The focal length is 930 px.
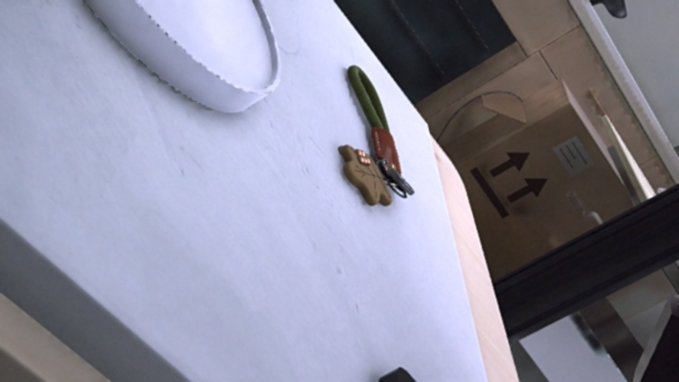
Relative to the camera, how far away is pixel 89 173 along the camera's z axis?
299mm

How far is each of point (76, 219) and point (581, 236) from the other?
138.4 cm

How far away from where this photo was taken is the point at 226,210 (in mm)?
373

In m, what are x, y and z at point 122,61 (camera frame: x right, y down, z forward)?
(-0.084, -0.050, 0.362)

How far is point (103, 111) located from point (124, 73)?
0.035 m

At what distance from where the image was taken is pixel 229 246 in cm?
35.9

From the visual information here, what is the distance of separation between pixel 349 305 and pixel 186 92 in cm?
12.5

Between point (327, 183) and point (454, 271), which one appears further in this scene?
point (454, 271)

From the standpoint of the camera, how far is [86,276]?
0.268 metres

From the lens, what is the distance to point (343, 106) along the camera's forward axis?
61.0 cm

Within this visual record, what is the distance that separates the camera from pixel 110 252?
0.286m

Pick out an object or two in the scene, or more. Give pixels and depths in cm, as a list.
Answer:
- keychain [375, 190]: 54.7 cm

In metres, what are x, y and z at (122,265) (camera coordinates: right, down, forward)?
(-0.067, 0.023, 0.287)

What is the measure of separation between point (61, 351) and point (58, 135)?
69 mm

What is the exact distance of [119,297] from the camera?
0.909 feet

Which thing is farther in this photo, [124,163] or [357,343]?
[357,343]

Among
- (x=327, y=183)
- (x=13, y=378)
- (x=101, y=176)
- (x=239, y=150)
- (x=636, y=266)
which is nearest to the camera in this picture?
(x=13, y=378)

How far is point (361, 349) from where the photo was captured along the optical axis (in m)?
0.419
